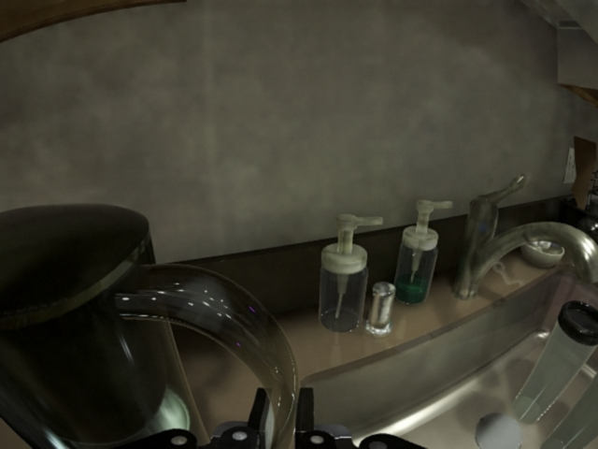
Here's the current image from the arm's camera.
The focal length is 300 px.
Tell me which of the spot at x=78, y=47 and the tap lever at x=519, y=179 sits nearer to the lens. the spot at x=78, y=47
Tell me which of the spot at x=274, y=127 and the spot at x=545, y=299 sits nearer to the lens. the spot at x=274, y=127
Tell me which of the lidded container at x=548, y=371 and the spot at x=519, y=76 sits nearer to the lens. the lidded container at x=548, y=371
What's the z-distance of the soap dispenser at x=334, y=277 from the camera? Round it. 15 in
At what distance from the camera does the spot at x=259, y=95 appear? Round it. 13 in
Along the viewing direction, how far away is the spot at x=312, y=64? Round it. 14 in
